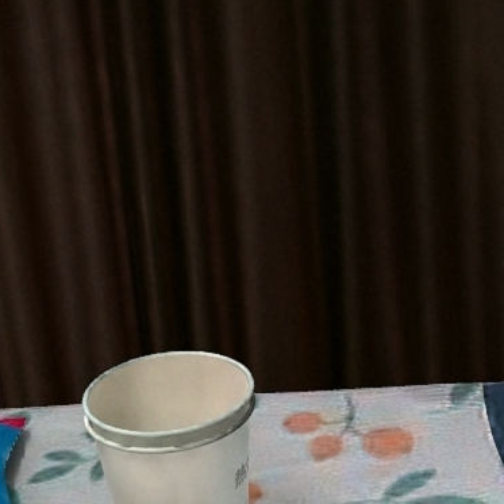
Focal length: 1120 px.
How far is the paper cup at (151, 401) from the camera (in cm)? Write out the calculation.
True size: about 7.1 cm
Edge pixels: (82, 410), (253, 389)
Size in pixels = sqrt((253 - 82)^2 + (410 - 389)^2) = 172 px
Depth = focal length * true size / size in pixels = 1120 * 7.1 / 172 = 46.2 cm
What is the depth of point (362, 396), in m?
0.621
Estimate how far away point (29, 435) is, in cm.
61.2
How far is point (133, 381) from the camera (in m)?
0.497
